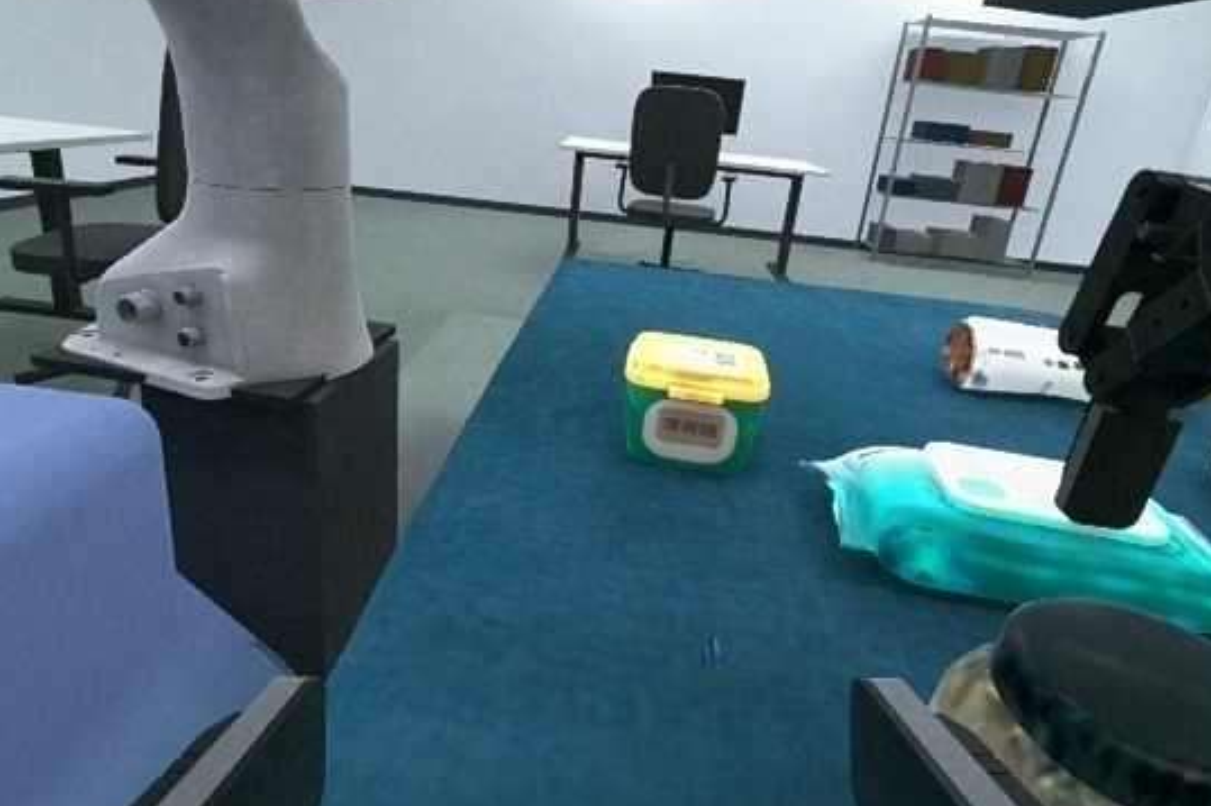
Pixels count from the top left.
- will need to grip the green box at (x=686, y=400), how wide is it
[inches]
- 3.3 inches.
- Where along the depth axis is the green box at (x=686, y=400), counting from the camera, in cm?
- 42.5 centimeters.
